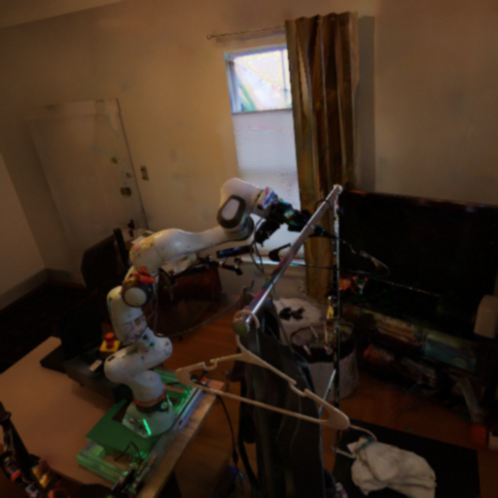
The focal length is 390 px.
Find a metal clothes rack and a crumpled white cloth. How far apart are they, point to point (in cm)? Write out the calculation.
Metal clothes rack: at (335, 376), depth ≈ 159.2 cm
Crumpled white cloth: at (382, 473), depth ≈ 158.6 cm
Offset in the image plane ≈ 43.5 cm
Depth offset = 159.2 − 158.6 = 0.6 cm
Total distance = √(offset in the image plane² + depth offset²) = √(43.5² + 0.6²) = 43.5 cm
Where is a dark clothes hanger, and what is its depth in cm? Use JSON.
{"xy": [382, 271], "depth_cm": 116.6}
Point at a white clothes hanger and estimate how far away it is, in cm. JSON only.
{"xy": [338, 422], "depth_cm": 74.6}
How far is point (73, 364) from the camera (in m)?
1.839
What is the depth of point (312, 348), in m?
2.429
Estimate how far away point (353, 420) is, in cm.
188.4
